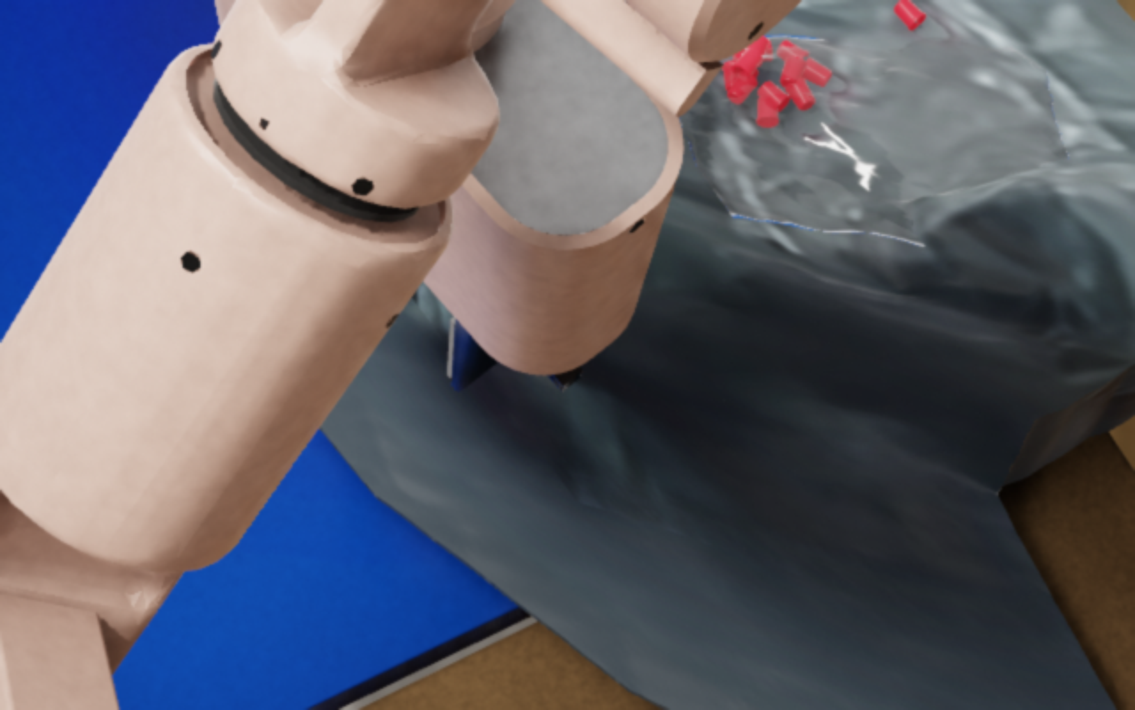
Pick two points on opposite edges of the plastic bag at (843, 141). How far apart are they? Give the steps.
True size ~ 13.4 cm
Edge pixels: (688, 141), (1062, 141)
Apparent size = 1062 - 688 = 374 px
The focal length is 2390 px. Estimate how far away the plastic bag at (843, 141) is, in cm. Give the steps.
Distance from the camera = focal length * true size / apparent size = 2390 * 13.4 / 374 = 85.6 cm
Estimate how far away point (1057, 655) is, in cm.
76.7
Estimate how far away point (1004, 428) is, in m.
0.782
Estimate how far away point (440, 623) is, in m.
0.809
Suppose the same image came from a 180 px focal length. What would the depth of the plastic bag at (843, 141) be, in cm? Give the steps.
Distance from the camera = focal length * true size / apparent size = 180 * 13.4 / 374 = 6.4 cm
